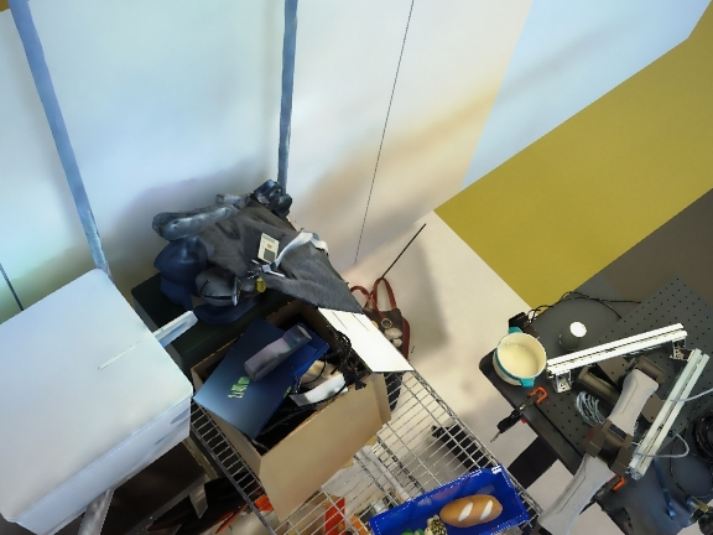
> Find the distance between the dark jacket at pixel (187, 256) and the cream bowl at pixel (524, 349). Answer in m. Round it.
approx. 0.9 m
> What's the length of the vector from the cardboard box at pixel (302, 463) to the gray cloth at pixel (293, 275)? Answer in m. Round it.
approx. 0.4 m
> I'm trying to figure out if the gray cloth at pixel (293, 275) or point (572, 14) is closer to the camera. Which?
the gray cloth at pixel (293, 275)
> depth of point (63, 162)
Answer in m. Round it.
approx. 1.4 m
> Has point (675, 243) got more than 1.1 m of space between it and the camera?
yes
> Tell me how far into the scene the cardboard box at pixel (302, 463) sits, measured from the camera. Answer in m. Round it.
approx. 1.8 m
